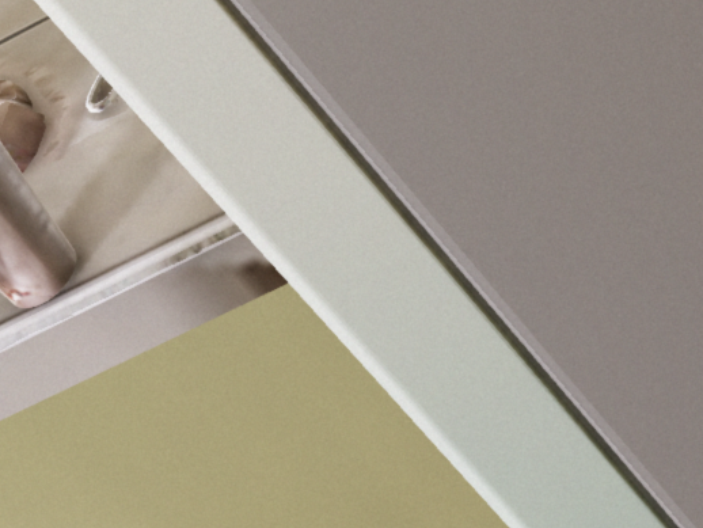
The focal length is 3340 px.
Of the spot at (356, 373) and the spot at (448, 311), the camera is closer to the spot at (448, 311).
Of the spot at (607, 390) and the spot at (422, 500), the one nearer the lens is the spot at (607, 390).
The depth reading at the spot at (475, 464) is 102.1 centimetres.
